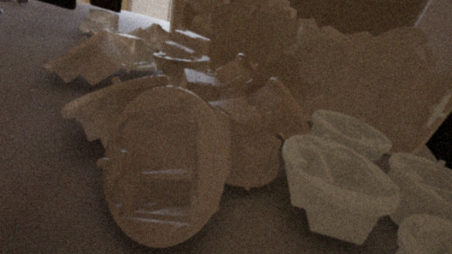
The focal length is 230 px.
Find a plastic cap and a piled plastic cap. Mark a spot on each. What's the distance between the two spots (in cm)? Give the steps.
Plastic cap: pixel (103, 61), depth ≈ 9.6 cm
Piled plastic cap: pixel (325, 191), depth ≈ 4.9 cm
Difference in the image plane ≈ 8.3 cm
Depth difference = 9.6 - 4.9 = 4.7 cm
Total distance = √(difference in the image plane² + depth difference²) = √(8.3² + 4.7²) = 9.5 cm
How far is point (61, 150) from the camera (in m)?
0.063
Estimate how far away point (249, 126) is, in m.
0.068
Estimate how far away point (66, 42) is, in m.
0.150
